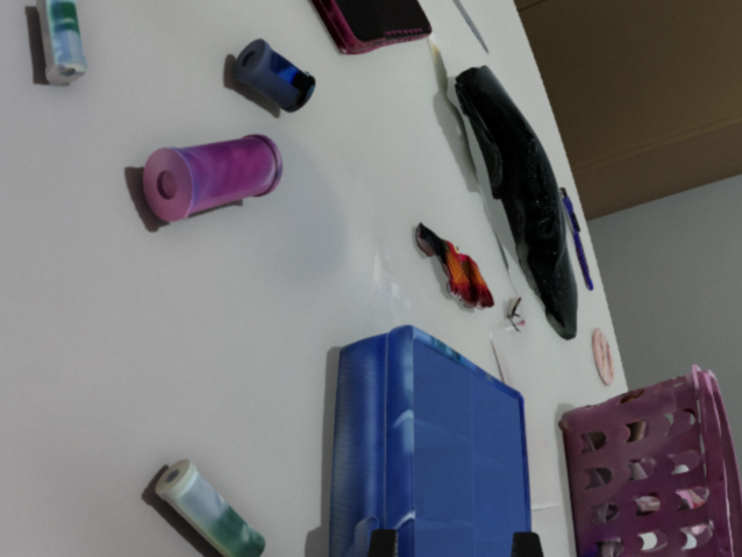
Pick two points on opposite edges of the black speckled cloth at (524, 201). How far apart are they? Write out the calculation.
Actual span ~ 5.0 cm
Edge pixels: (504, 209), (559, 189)
Span in the image = sqrt((559 - 504)**2 + (209 - 189)**2) = 59 px
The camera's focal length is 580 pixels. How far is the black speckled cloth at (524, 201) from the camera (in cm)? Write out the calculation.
Distance = focal length * actual span / span in the image = 580 * 5.0 / 59 = 49.2 cm
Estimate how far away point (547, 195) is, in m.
0.454
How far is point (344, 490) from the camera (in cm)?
23.0
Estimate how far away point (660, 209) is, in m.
1.581
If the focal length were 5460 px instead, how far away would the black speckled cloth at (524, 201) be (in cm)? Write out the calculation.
Distance = focal length * actual span / span in the image = 5460 * 5.0 / 59 = 462.7 cm
